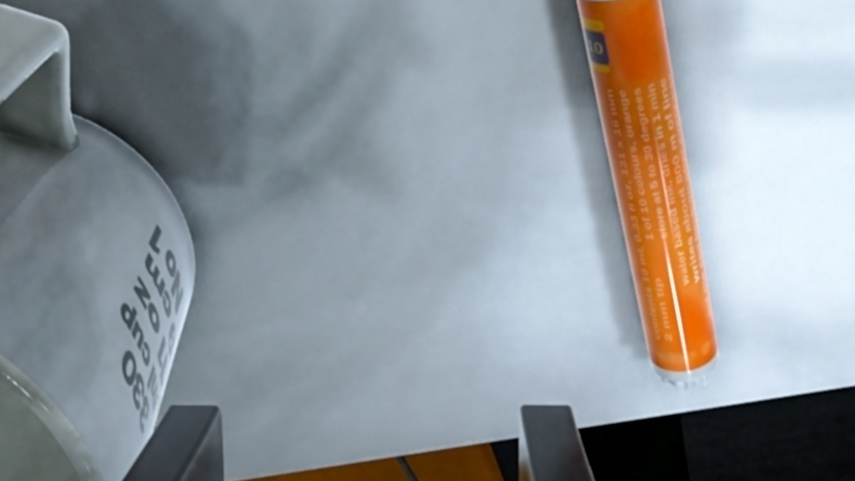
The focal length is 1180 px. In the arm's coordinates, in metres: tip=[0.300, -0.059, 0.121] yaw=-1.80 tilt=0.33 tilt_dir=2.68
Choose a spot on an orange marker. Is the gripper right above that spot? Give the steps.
Orange marker: pixel (650, 203)
Spot straight below the gripper: (432, 137)
Offset right in the picture ≈ 0.047 m
Offset up in the picture ≈ -0.005 m
Picture right, in the arm's axes = (cos(yaw), sin(yaw)) = (cos(-1.80), sin(-1.80)) = (-0.227, -0.974)
Picture up, in the arm's axes = (-sin(yaw), cos(yaw)) = (0.974, -0.227)
Move = offset right × picture right + offset up × picture up = 0.047 × (-0.227, -0.974) + (-0.005) × (0.974, -0.227) = (-0.016, -0.045) m
New position = tip + move = (0.300, -0.059) + (-0.016, -0.045) = (0.284, -0.104) m
Distance to move = √((-0.016)² + (-0.045)²) = 0.048 m
Lined up (within 0.02 m)? 0.048 ≥ 0.02, so no
